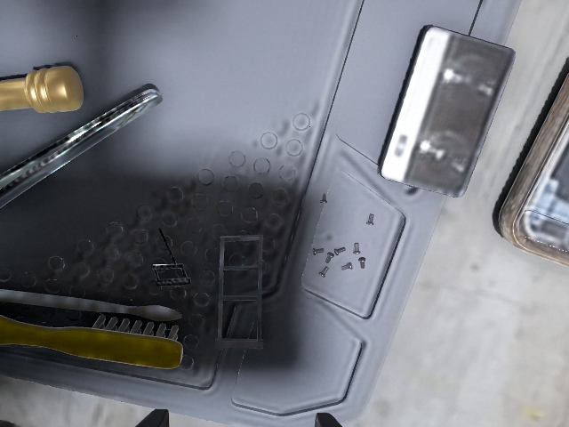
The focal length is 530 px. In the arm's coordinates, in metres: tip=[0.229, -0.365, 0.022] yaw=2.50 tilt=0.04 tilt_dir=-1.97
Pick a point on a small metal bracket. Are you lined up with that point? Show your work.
Small metal bracket: pixel (165, 283)
Where the gripper would land: (252, 284)
Offset right in the image ≈ -0.028 m
Offset up in the image ≈ 0.001 m
Image right, in the arm's axes = (cos(yaw), sin(yaw)) = (cos(2.50), sin(2.50)) = (-0.801, 0.598)
Image up, in the arm's axes = (-sin(yaw), cos(yaw)) = (-0.598, -0.801)
Move = offset right * image right + offset up * image up = -0.028 * (-0.801, 0.598) + 0.001 * (-0.598, -0.801) = (0.022, -0.018) m
Goal = tip + move = (0.229, -0.365) + (0.022, -0.018) = (0.251, -0.383) m
Distance to move = sqrt(0.022^2 + (-0.018)^2) = 0.028 m
Lined up (within 0.02 m)? 0.028 >= 0.02, so no
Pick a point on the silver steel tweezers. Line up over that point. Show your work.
Silver steel tweezers: pixel (22, 176)
Where the gripper would land: (252, 284)
Offset right in the image ≈ -0.068 m
Offset up in the image ≈ 0.038 m
Image right, in the arm's axes = (cos(yaw), sin(yaw)) = (cos(2.50), sin(2.50)) = (-0.801, 0.598)
Image up, in the arm's axes = (-sin(yaw), cos(yaw)) = (-0.598, -0.801)
Move = offset right * image right + offset up * image up = -0.068 * (-0.801, 0.598) + 0.038 * (-0.598, -0.801) = (0.032, -0.071) m
Goal = tip + move = (0.229, -0.365) + (0.032, -0.071) = (0.261, -0.436) m
Distance to move = sqrt(0.032^2 + (-0.071)^2) = 0.078 m
Lined up to begin with (within 0.02 m)? 0.078 >= 0.02, so no
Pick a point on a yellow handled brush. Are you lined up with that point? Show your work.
Yellow handled brush: pixel (107, 343)
Where the gripper would land: (252, 284)
Offset right in the image ≈ -0.045 m
Offset up in the image ≈ -0.015 m
Image right, in the arm's axes = (cos(yaw), sin(yaw)) = (cos(2.50), sin(2.50)) = (-0.801, 0.598)
Image up, in the arm's axes = (-sin(yaw), cos(yaw)) = (-0.598, -0.801)
Move = offset right * image right + offset up * image up = -0.045 * (-0.801, 0.598) + (-0.015) * (-0.598, -0.801) = (0.045, -0.015) m
Goal = tip + move = (0.229, -0.365) + (0.045, -0.015) = (0.274, -0.380) m
Distance to move = sqrt(0.045^2 + (-0.015)^2) = 0.047 m
Lined up (within 0.02 m)? 0.047 >= 0.02, so no
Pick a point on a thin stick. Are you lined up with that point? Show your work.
Thin stick: pixel (156, 316)
Where the gripper would land: (252, 284)
Offset right in the image ≈ -0.032 m
Offset up in the image ≈ -0.011 m
Image right, in the arm's axes = (cos(yaw), sin(yaw)) = (cos(2.50), sin(2.50)) = (-0.801, 0.598)
Image up, in the arm's axes = (-sin(yaw), cos(yaw)) = (-0.598, -0.801)
Move = offset right * image right + offset up * image up = -0.032 * (-0.801, 0.598) + (-0.011) * (-0.598, -0.801) = (0.032, -0.010) m
Goal = tip + move = (0.229, -0.365) + (0.032, -0.010) = (0.261, -0.375) m
Distance to move = sqrt(0.032^2 + (-0.010)^2) = 0.034 m
Lined up (within 0.02 m)? 0.034 >= 0.02, so no
